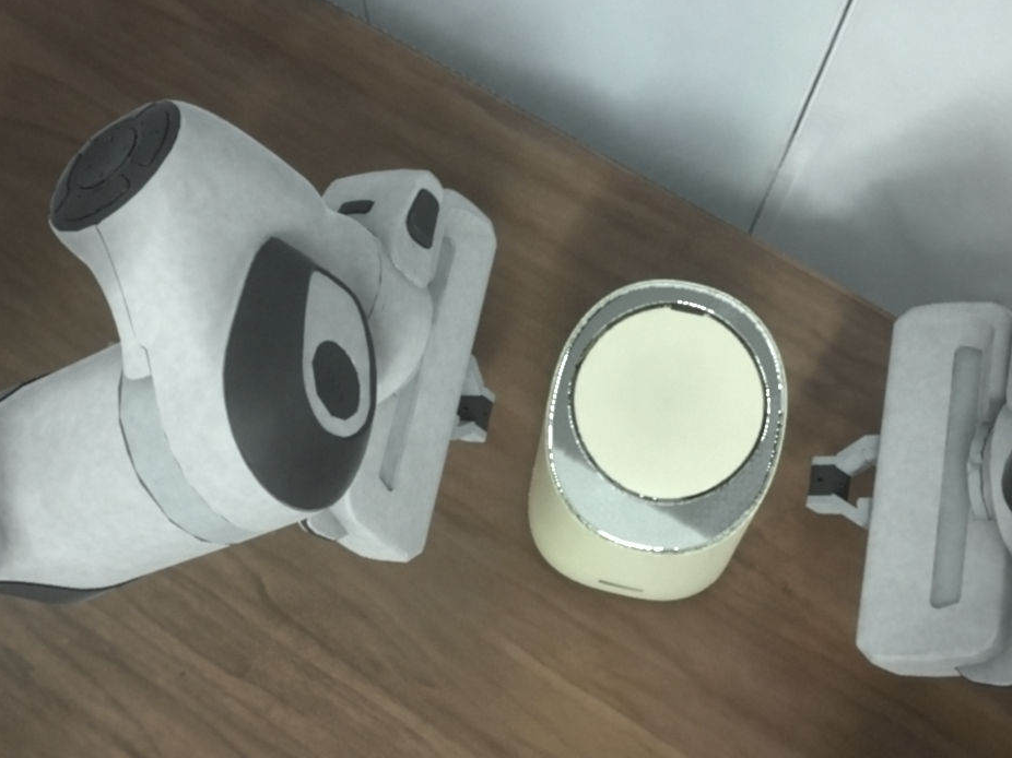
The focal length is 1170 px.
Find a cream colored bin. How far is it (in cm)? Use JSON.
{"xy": [640, 398], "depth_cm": 62.8}
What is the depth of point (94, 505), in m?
0.45
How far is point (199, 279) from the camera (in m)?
0.45
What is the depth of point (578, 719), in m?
0.70
